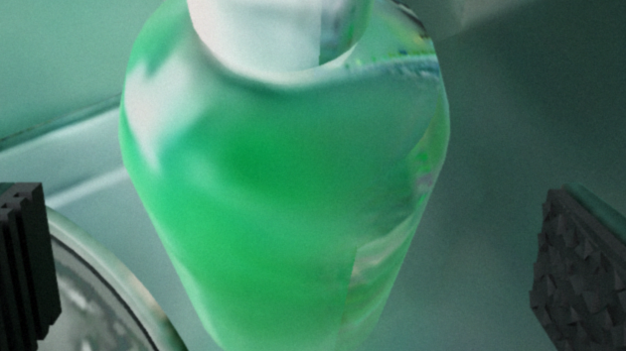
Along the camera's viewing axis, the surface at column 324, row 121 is 10.1 cm out.
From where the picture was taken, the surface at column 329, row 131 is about 10.1 cm away.
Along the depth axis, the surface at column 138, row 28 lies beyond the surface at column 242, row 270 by 9.4 cm.
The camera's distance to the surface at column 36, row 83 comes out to 20.9 cm.
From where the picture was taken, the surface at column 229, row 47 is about 9.1 cm away.
